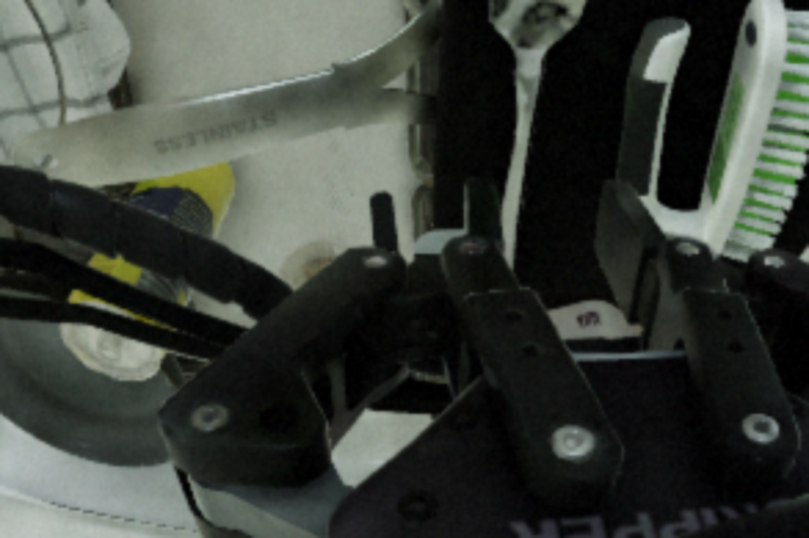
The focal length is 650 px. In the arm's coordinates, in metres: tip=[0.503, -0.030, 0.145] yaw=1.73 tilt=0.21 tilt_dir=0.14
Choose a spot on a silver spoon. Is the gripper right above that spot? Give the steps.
Silver spoon: at (525, 6)
Spot straight below the gripper: (522, 115)
Offset right in the image ≈ 0.000 m
Offset up in the image ≈ 0.036 m
Image right, in the arm's axes = (cos(yaw), sin(yaw)) = (cos(1.73), sin(1.73)) = (-0.159, 0.987)
Image up, in the arm's axes = (-sin(yaw), cos(yaw)) = (-0.987, -0.159)
Move = offset right · image right + offset up · image up = 0.000 · (-0.159, 0.987) + 0.036 · (-0.987, -0.159) = (-0.036, -0.006) m
Goal = tip + move = (0.503, -0.030) + (-0.036, -0.006) = (0.467, -0.036) m
Length of the move = √((-0.036)² + (-0.006)²) = 0.036 m
Lined up (within 0.02 m)? 0.036 ≥ 0.02, so no
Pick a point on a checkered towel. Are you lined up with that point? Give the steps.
Checkered towel: at (86, 45)
Spot straight below the gripper: (522, 115)
Offset right in the image ≈ -0.202 m
Offset up in the image ≈ -0.003 m
Image right, in the arm's axes = (cos(yaw), sin(yaw)) = (cos(1.73), sin(1.73)) = (-0.159, 0.987)
Image up, in the arm's axes = (-sin(yaw), cos(yaw)) = (-0.987, -0.159)
Move = offset right · image right + offset up · image up = -0.202 · (-0.159, 0.987) + (-0.003) · (-0.987, -0.159) = (0.035, -0.199) m
Goal = tip + move = (0.503, -0.030) + (0.035, -0.199) = (0.538, -0.229) m
Length of the move = √(0.035² + (-0.199)²) = 0.202 m
Lined up (within 0.02 m)? 0.202 ≥ 0.02, so no
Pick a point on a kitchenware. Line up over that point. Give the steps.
Kitchenware: at (241, 114)
Spot straight below the gripper: (522, 115)
Offset right in the image ≈ -0.096 m
Offset up in the image ≈ 0.001 m
Image right, in the arm's axes = (cos(yaw), sin(yaw)) = (cos(1.73), sin(1.73)) = (-0.159, 0.987)
Image up, in the arm's axes = (-sin(yaw), cos(yaw)) = (-0.987, -0.159)
Move = offset right · image right + offset up · image up = -0.096 · (-0.159, 0.987) + 0.001 · (-0.987, -0.159) = (0.014, -0.095) m
Goal = tip + move = (0.503, -0.030) + (0.014, -0.095) = (0.517, -0.125) m
Length of the move = √(0.014² + (-0.095)²) = 0.096 m
Lined up already (within 0.02 m)? 0.096 ≥ 0.02, so no
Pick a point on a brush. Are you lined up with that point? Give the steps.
Brush: at (780, 95)
Spot straight below the gripper: (522, 115)
Offset right in the image ≈ 0.085 m
Offset up in the image ≈ 0.021 m
Image right, in the arm's axes = (cos(yaw), sin(yaw)) = (cos(1.73), sin(1.73)) = (-0.159, 0.987)
Image up, in the arm's axes = (-sin(yaw), cos(yaw)) = (-0.987, -0.159)
Move = offset right · image right + offset up · image up = 0.085 · (-0.159, 0.987) + 0.021 · (-0.987, -0.159) = (-0.034, 0.081) m
Goal = tip + move = (0.503, -0.030) + (-0.034, 0.081) = (0.469, 0.051) m
Length of the move = √((-0.034)² + 0.081²) = 0.088 m
Lined up (within 0.02 m)? 0.088 ≥ 0.02, so no
